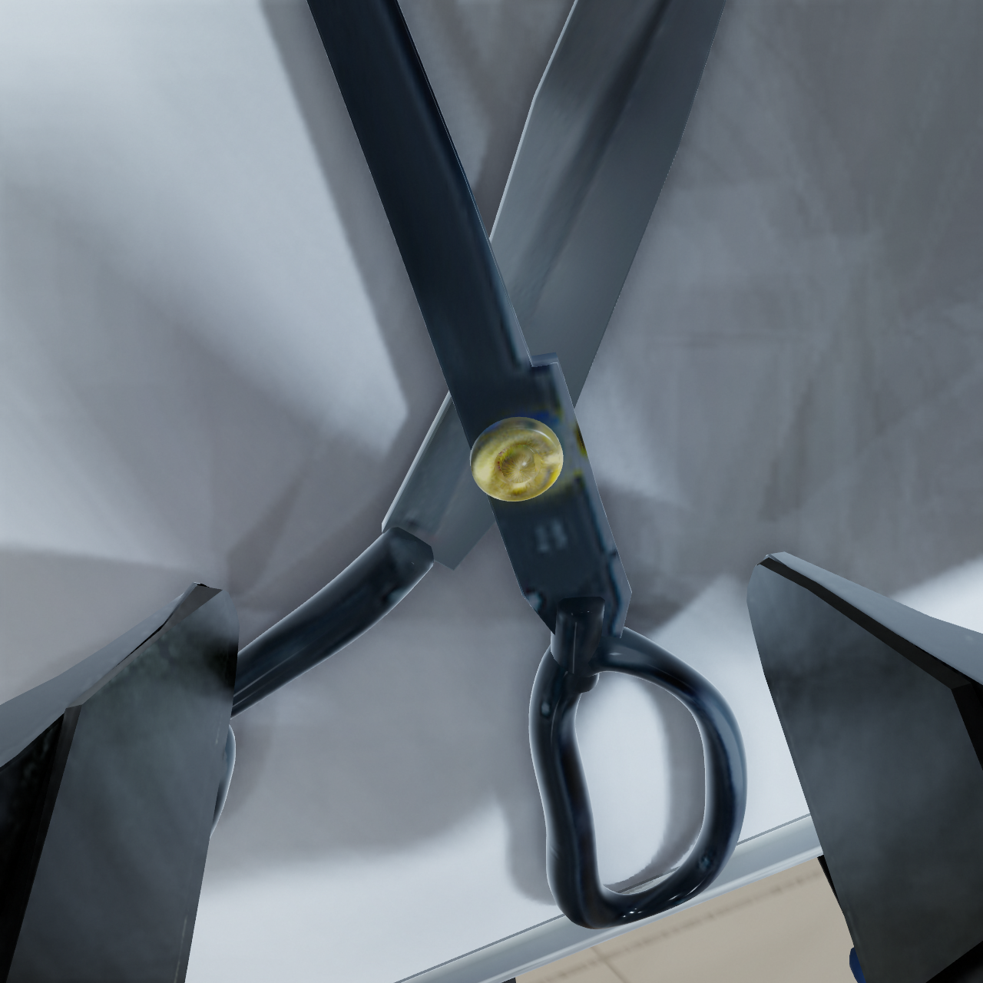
[request] tool tip to the spot at pixel 646,76, distance please
Give it in centimetres.
[reply] 7.3
[request] how far forward along the approach axis is the spot at pixel 590,135 relative to the finger tips
Give it in centimetres.
[reply] 2.3
[request] What's the remaining forward stroke to the spot at pixel 590,67, in centimetres?
[reply] 2.6
